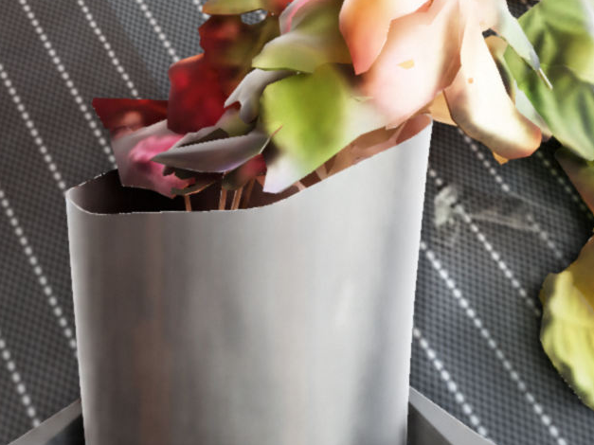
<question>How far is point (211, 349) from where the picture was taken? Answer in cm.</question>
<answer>6</answer>
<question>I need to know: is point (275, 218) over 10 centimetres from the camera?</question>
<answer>no</answer>
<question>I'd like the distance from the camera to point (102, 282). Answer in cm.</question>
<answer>7</answer>
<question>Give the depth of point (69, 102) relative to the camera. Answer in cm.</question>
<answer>15</answer>
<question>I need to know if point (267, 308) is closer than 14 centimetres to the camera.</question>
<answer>yes</answer>
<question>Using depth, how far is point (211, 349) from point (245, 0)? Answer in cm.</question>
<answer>8</answer>
